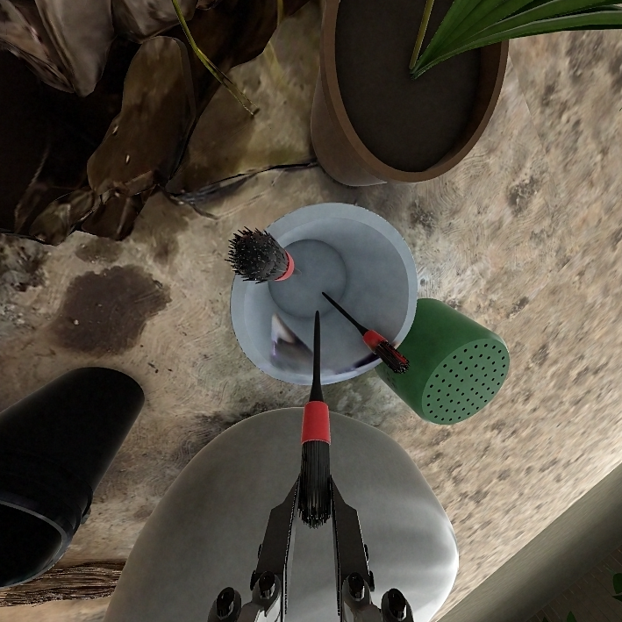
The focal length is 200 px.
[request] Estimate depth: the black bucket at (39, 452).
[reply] 9.3 inches.
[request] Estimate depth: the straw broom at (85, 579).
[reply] 19.9 inches.
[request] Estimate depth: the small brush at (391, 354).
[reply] 9.7 inches.
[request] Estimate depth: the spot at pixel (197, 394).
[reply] 16.3 inches.
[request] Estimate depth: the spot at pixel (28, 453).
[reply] 9.0 inches.
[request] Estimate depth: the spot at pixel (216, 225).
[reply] 12.2 inches.
